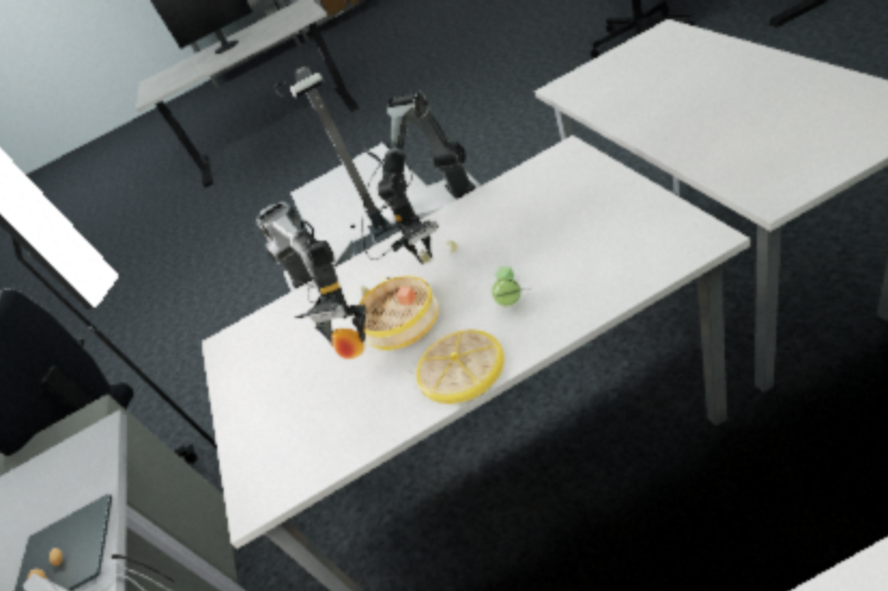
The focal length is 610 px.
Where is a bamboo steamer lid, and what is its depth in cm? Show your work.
Pixel: (474, 355)
Endpoints: (419, 387), (500, 346)
Apparent size = sqrt((500 - 419)^2 + (387 - 346)^2) = 91 px
True size: about 21.6 cm
Depth = focal length * true size / apparent size = 610 * 21.6 / 91 = 144.8 cm
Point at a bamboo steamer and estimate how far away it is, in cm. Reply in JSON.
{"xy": [400, 332], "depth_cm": 156.6}
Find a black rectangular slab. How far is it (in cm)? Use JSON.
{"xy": [80, 551], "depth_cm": 151.6}
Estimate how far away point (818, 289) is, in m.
2.202
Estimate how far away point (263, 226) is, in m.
1.604
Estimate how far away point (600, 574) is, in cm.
178.4
